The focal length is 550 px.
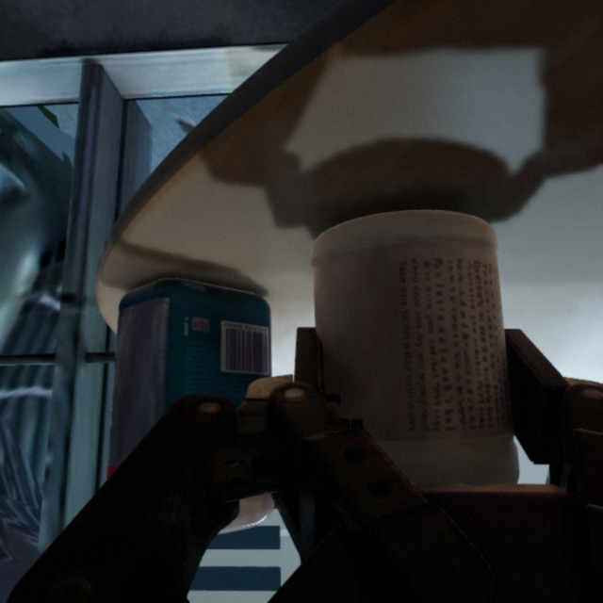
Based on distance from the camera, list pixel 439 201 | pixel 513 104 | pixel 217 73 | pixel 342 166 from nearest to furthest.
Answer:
pixel 513 104
pixel 342 166
pixel 439 201
pixel 217 73

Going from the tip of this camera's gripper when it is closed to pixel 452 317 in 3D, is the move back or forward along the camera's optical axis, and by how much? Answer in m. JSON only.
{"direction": "back", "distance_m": 0.034}

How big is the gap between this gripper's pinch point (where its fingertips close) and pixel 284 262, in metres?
0.055

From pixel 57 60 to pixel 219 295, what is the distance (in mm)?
1764

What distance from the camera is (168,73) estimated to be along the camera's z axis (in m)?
1.728

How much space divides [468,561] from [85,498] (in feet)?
5.331

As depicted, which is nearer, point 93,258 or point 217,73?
point 93,258

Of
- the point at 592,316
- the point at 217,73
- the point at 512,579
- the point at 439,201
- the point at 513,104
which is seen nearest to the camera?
the point at 512,579

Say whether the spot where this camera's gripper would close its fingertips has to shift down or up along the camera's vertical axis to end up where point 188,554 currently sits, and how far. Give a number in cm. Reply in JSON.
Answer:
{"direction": "down", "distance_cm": 3.1}

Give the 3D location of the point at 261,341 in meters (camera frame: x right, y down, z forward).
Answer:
(-0.016, 0.016, 0.226)

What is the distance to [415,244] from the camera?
5.47 inches

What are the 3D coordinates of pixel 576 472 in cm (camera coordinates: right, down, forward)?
(4.7, 2.9, 9.4)

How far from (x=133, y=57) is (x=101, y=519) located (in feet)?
5.938

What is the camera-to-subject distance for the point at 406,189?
141 mm

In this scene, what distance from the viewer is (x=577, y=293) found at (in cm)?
25.8

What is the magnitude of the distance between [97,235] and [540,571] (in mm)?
1680

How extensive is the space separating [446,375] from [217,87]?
184.0cm

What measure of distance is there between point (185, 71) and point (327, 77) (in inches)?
70.76

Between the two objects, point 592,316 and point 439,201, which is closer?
point 439,201

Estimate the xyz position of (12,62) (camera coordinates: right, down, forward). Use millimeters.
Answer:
(-871, -721, 1670)

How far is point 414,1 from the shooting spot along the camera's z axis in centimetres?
8.0

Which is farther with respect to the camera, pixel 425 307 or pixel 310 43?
pixel 425 307

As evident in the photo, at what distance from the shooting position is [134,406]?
7.84 inches

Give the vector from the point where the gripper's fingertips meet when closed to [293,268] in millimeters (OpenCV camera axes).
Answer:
(-34, -28, 35)

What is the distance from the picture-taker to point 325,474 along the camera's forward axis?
9.1 centimetres

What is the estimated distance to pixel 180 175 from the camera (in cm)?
13.2

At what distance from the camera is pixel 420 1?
80mm
